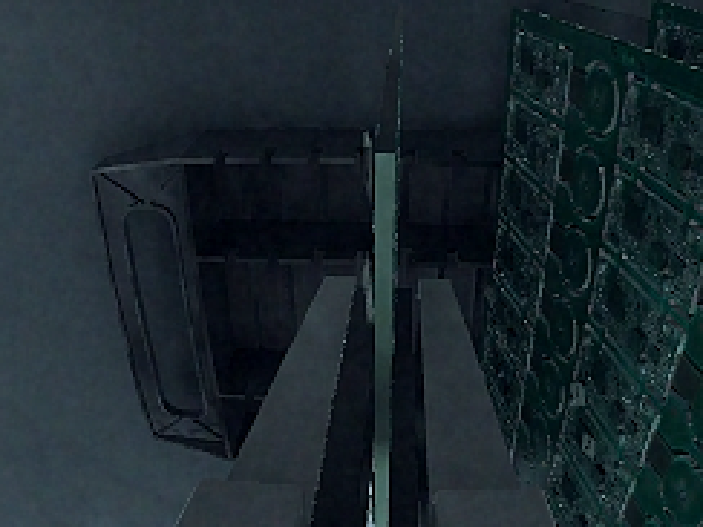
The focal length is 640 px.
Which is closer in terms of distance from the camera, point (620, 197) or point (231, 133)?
point (620, 197)

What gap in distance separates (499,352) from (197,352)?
11.6 centimetres

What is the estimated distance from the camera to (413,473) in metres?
0.045

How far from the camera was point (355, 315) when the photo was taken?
7.1cm

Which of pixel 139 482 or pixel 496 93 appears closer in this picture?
pixel 496 93

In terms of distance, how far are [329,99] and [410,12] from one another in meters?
0.042

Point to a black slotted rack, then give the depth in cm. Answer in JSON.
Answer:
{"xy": [217, 306], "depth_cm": 24.5}

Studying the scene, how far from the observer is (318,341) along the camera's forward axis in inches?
2.52

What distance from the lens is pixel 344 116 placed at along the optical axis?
224 mm

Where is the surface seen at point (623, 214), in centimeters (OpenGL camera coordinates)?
(6.0, 1.1, -13.1)

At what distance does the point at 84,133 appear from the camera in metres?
0.233

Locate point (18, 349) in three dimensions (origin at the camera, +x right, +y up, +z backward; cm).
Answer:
(-16.8, -4.2, -28.9)

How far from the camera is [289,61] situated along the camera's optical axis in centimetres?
21.5

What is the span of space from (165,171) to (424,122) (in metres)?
0.092

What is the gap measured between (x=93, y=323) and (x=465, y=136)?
0.184m

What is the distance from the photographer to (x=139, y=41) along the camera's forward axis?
214 millimetres

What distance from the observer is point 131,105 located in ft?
0.743

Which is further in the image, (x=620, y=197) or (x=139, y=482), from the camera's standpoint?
(x=139, y=482)
